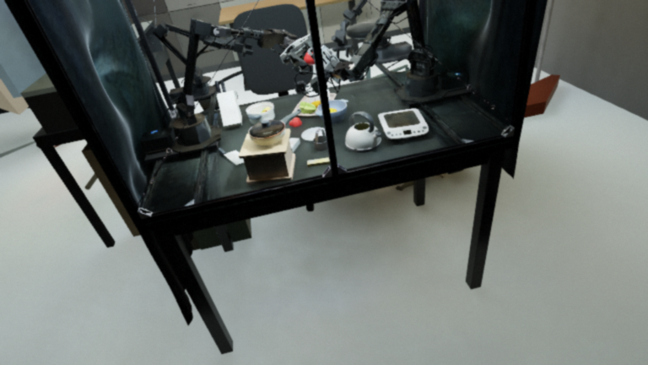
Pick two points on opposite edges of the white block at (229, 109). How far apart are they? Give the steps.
Real span ~ 14.3 cm
Edge pixels: (226, 92), (233, 126)
Apparent span = sqrt((233 - 226)**2 + (126 - 92)**2) = 35 px
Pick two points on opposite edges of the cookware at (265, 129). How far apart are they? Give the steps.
Real span ~ 11.6 cm
Edge pixels: (249, 129), (284, 129)
Apparent span = 284 - 249 = 35 px
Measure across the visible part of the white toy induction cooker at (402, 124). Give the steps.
Real span ~ 15.4 cm
Edge pixels: (383, 128), (425, 121)
Apparent span = sqrt((425 - 383)**2 + (128 - 121)**2) = 43 px
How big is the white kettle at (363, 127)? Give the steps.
Real span ~ 13.9 cm
Edge pixels: (363, 111), (363, 152)
Apparent span = 152 - 111 = 41 px
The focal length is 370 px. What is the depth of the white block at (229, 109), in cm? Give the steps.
Distance from the camera = focal length * real span / apparent span = 370 * 14.3 / 35 = 151.2 cm
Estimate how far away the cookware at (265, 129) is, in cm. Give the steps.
Distance from the camera = focal length * real span / apparent span = 370 * 11.6 / 35 = 122.6 cm
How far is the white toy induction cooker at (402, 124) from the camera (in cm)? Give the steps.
Distance from the camera = focal length * real span / apparent span = 370 * 15.4 / 43 = 132.5 cm
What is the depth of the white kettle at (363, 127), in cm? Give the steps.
Distance from the camera = focal length * real span / apparent span = 370 * 13.9 / 41 = 125.4 cm
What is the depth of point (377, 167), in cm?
118.2
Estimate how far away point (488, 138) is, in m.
1.22
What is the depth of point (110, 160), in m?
0.99
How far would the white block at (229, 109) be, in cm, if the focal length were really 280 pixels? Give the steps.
Distance from the camera = focal length * real span / apparent span = 280 * 14.3 / 35 = 114.4 cm
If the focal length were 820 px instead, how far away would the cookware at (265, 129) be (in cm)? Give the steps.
Distance from the camera = focal length * real span / apparent span = 820 * 11.6 / 35 = 271.8 cm
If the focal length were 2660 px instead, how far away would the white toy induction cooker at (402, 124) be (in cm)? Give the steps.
Distance from the camera = focal length * real span / apparent span = 2660 * 15.4 / 43 = 952.7 cm
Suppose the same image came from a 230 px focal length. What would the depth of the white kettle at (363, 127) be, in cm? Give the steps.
Distance from the camera = focal length * real span / apparent span = 230 * 13.9 / 41 = 78.0 cm
